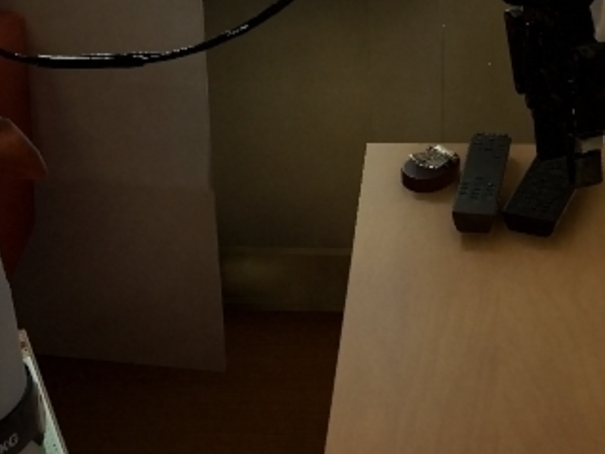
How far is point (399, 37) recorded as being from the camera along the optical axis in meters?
2.46

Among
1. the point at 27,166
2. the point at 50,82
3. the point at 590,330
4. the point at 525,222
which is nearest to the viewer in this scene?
the point at 590,330

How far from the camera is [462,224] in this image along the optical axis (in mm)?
1594

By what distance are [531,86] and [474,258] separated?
0.51m

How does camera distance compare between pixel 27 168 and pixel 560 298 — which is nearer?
pixel 560 298

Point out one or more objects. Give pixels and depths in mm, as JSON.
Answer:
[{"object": "small black remote", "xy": [481, 189], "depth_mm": 1624}, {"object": "small dark gadget", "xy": [428, 168], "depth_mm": 1682}]

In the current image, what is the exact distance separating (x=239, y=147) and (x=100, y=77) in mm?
300

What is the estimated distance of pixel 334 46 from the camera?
2.48 m

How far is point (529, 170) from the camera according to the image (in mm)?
1653

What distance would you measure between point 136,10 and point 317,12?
0.29 meters

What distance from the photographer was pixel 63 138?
2.46m

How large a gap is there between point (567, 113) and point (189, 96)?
1.41 m

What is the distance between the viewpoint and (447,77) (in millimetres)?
2489

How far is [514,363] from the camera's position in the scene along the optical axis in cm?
142.8

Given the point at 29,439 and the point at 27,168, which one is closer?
the point at 29,439

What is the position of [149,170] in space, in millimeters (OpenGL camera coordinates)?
(-236, 87, -2458)

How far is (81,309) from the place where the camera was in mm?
2609

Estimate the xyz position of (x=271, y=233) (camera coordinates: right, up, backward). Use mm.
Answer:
(-52, -11, -2692)
